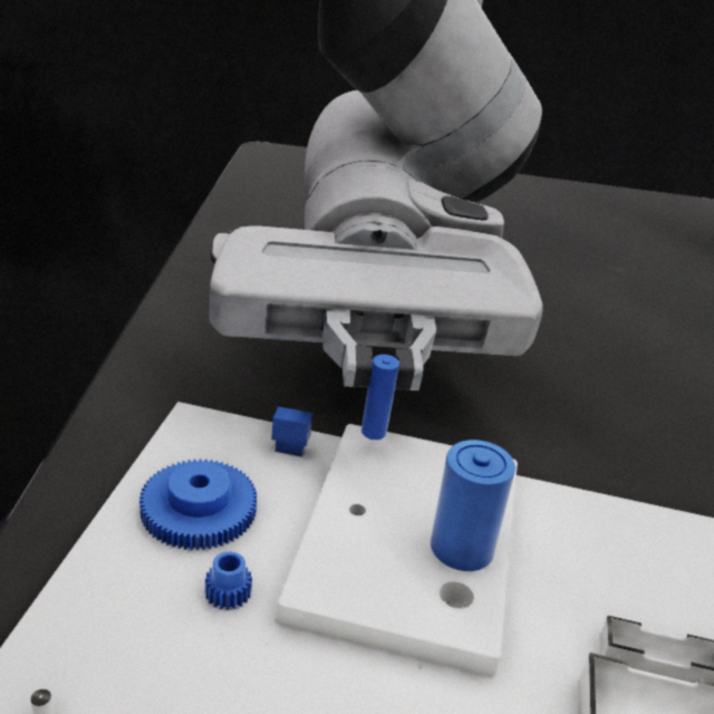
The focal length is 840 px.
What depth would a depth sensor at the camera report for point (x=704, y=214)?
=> 0.97 metres
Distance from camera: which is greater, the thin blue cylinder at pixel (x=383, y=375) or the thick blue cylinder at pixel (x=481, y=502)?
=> The thin blue cylinder
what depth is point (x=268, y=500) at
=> 0.47 metres
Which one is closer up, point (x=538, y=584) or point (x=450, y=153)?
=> Point (x=538, y=584)
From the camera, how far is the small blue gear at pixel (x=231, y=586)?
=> 0.40 metres
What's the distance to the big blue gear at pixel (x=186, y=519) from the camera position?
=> 0.44 metres
